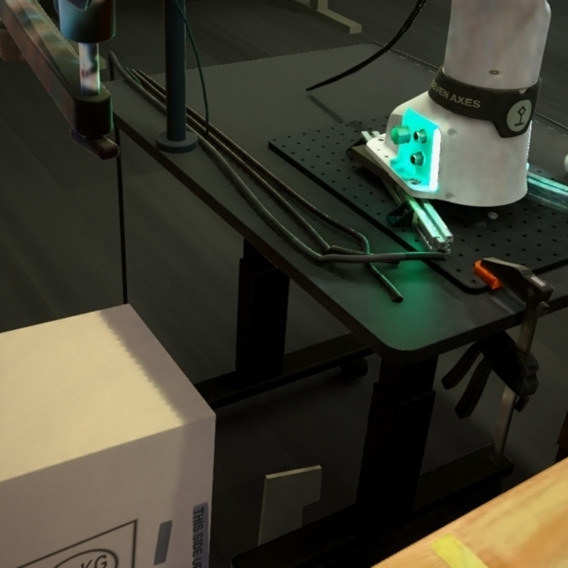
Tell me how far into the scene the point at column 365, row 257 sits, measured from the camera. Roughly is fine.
3 ft

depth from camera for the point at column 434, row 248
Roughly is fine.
3 ft

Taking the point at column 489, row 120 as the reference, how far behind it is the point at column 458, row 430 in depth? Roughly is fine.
3 ft

